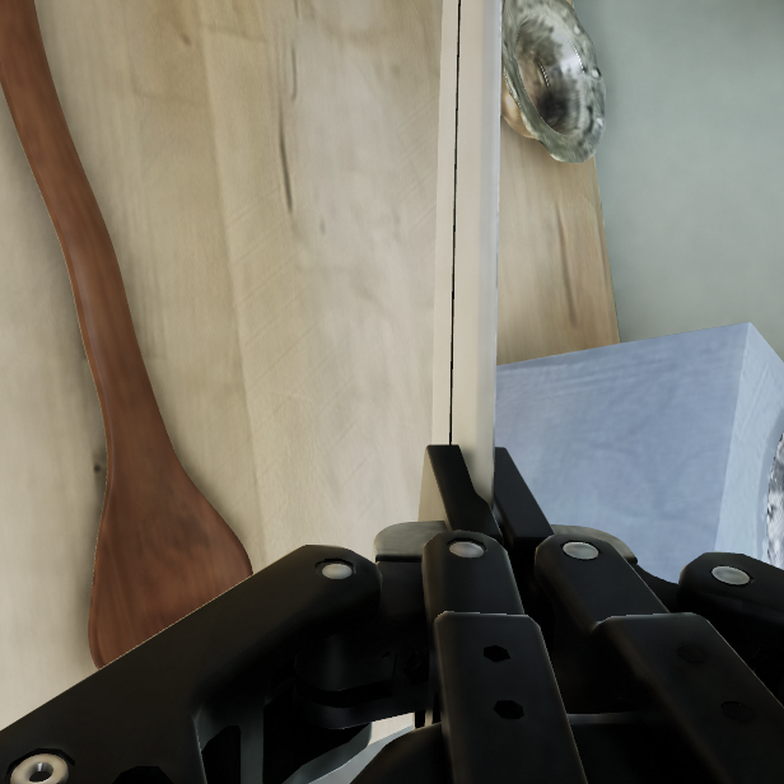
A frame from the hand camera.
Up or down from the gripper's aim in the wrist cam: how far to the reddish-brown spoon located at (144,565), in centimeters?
down by 8.4 centimeters
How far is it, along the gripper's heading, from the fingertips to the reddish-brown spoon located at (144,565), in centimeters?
about 12.0 centimeters
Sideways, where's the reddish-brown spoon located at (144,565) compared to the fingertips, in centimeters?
left by 8.0 centimeters
